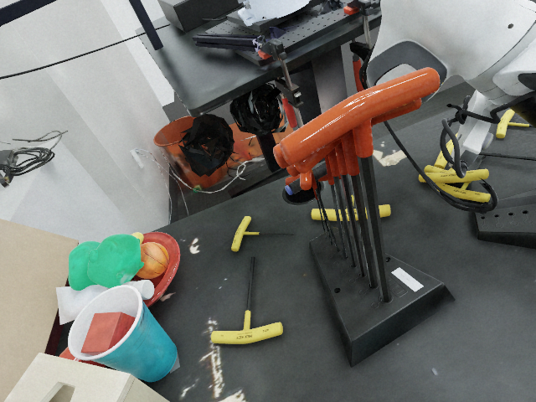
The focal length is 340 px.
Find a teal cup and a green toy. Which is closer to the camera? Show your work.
Teal cup: at (143, 343), depth ≈ 42.0 cm
Green toy: at (105, 257), depth ≈ 49.5 cm
Depths: 42.0 < 49.5
Answer: teal cup
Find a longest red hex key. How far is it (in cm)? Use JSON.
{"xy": [321, 128], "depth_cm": 23.8}
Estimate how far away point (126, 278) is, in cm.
51.2
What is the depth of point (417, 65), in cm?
38.1
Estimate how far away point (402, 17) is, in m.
0.36
